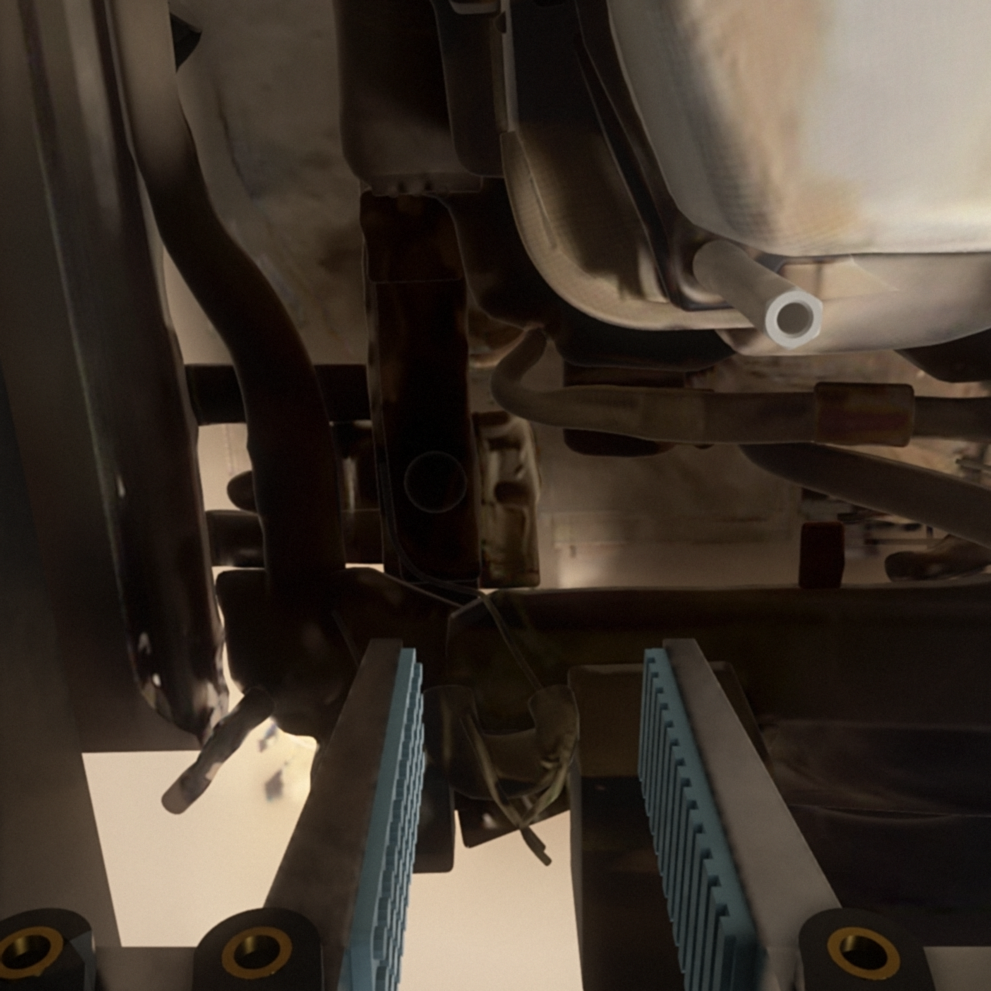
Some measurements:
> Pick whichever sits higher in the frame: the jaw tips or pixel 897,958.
The jaw tips are higher in the frame.
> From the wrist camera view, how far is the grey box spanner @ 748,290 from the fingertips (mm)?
116 millimetres in a straight line.
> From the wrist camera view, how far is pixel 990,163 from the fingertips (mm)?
148 millimetres in a straight line.
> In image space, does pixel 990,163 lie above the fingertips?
Yes.
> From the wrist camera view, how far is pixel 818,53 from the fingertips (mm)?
141 millimetres in a straight line.
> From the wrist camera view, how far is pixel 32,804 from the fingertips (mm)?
384 millimetres in a straight line.
